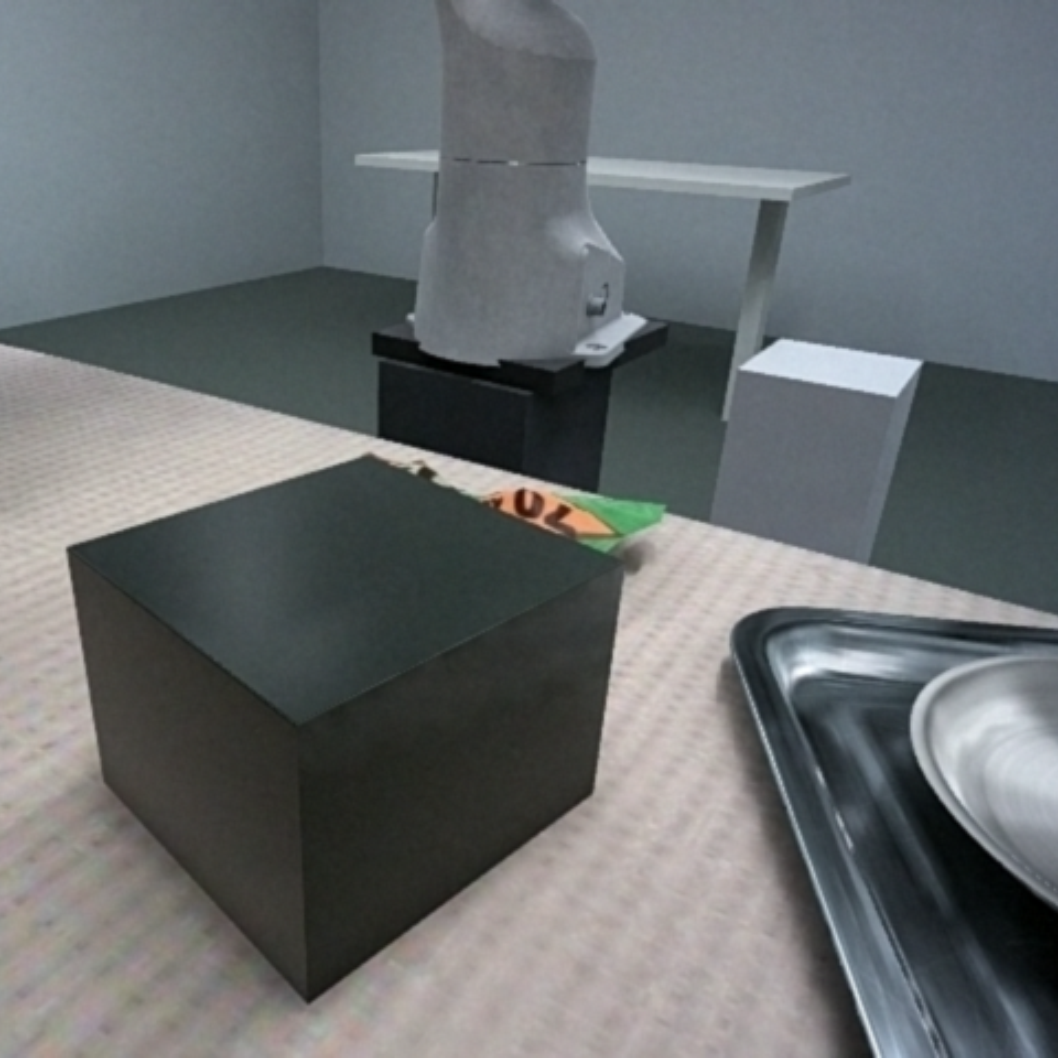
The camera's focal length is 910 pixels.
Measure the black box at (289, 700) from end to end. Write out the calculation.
Real size ~ 13.9 cm
Edge pixels: (134, 815), (530, 522)
Size in the image = sqrt((530 - 134)**2 + (815 - 522)**2) = 493 px
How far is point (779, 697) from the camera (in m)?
0.299
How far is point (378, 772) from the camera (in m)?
0.201
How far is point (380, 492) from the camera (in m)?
0.281
